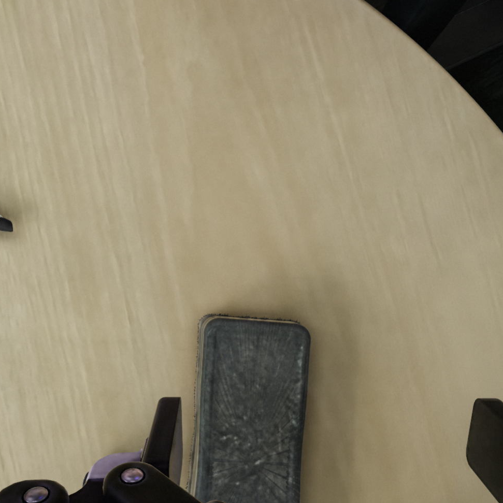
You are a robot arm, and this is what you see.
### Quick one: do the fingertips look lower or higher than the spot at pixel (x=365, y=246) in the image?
The fingertips are lower in the image.

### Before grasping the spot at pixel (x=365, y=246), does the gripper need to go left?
no

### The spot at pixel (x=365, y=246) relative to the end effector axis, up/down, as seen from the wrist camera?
You need 3.4 cm up.

